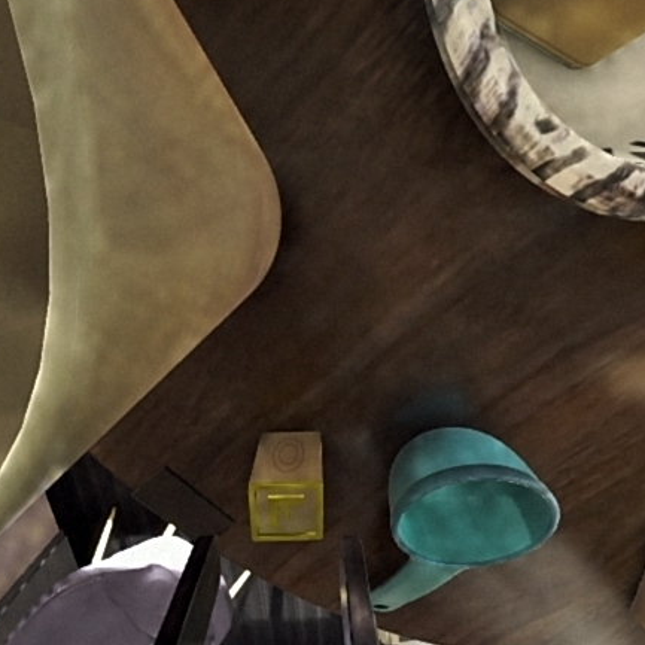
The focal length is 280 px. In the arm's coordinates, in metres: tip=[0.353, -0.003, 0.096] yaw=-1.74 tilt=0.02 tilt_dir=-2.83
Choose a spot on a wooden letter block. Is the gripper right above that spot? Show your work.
Wooden letter block: pixel (291, 475)
Spot straight below the gripper: (283, 519)
Error right in the image ~ 0.003 m
Error up in the image ~ 0.019 m
Image right, in the arm's axes = (cos(yaw), sin(yaw)) = (cos(-1.74), sin(-1.74)) = (-0.168, -0.986)
Image up, in the arm's axes = (-sin(yaw), cos(yaw)) = (0.986, -0.168)
Move = error right * image right + error up * image up = 0.003 * (-0.168, -0.986) + 0.019 * (0.986, -0.168) = (0.018, -0.006) m
New position = tip + move = (0.353, -0.003) + (0.018, -0.006) = (0.371, -0.009) m
Length of the move = sqrt(0.018**2 + (-0.006)**2) = 0.019 m
Lined up (within 0.02 m)? 0.019 < 0.02, so yes
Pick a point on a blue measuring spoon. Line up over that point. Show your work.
Blue measuring spoon: pixel (502, 513)
Spot straight below the gripper: (283, 519)
Error right in the image ~ 0.097 m
Error up in the image ~ -0.011 m (measured in the arm's xy plane; from this camera angle, the point appears above the landing spot)
Image right, in the arm's axes = (cos(yaw), sin(yaw)) = (cos(-1.74), sin(-1.74)) = (-0.168, -0.986)
Image up, in the arm's axes = (-sin(yaw), cos(yaw)) = (0.986, -0.168)
Move = error right * image right + error up * image up = 0.097 * (-0.168, -0.986) + (-0.011) * (0.986, -0.168) = (-0.027, -0.094) m
New position = tip + move = (0.353, -0.003) + (-0.027, -0.094) = (0.326, -0.097) m
Length of the move = sqrt((-0.027)**2 + (-0.094)**2) = 0.098 m
Already lined up (within 0.02 m)? 0.098 >= 0.02, so no
